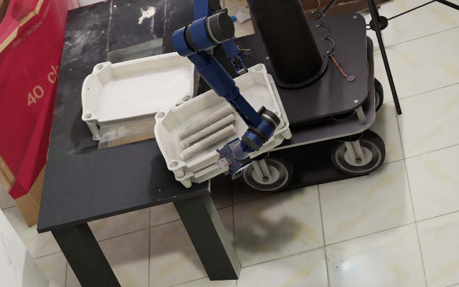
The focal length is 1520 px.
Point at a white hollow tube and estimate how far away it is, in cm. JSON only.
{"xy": [187, 131], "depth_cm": 471.0}
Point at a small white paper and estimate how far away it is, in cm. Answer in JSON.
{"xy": [243, 17], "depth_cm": 590.9}
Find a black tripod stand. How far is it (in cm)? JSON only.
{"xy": [379, 21], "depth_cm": 540.8}
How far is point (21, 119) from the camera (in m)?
5.298
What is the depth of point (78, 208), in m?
4.745
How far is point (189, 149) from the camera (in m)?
4.645
